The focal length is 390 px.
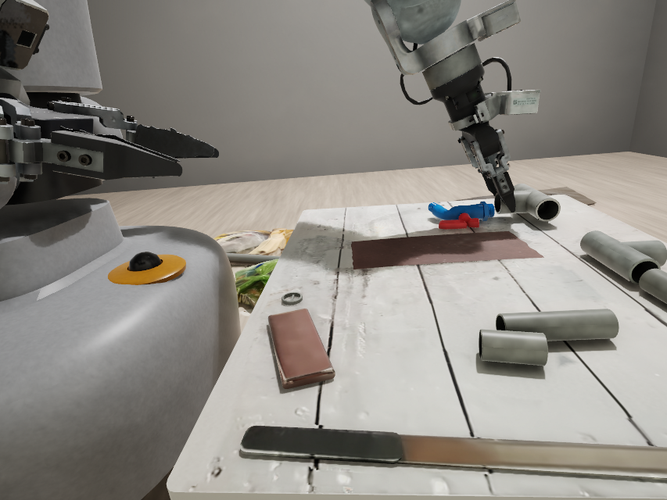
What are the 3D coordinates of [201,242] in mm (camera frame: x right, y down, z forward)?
(-211, -12, 620)

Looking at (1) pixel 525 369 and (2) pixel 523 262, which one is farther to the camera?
(2) pixel 523 262

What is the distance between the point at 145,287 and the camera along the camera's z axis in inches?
18.13

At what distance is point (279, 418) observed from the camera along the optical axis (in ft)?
0.792

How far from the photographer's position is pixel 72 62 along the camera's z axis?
16.93 inches

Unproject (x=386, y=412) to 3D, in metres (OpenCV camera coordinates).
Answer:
(0.032, 0.099, 0.241)

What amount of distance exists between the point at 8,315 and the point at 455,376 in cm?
44.3

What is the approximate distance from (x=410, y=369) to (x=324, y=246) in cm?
27.5

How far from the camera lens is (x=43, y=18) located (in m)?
0.232

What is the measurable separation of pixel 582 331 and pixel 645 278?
11.4 centimetres

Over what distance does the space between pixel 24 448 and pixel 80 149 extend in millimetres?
285

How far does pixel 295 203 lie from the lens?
1905mm

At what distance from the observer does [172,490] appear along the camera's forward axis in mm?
199

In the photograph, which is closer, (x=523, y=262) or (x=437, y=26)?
(x=523, y=262)

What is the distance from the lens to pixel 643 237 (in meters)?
0.475

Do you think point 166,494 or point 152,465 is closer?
point 152,465

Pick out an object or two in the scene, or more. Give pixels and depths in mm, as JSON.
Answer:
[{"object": "brown sandpaper sheet", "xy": [394, 254], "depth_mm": 482}, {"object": "brown sanding block", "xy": [297, 338], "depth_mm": 308}, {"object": "long flat blade", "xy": [355, 442], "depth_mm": 217}]

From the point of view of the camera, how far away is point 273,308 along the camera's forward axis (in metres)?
0.376
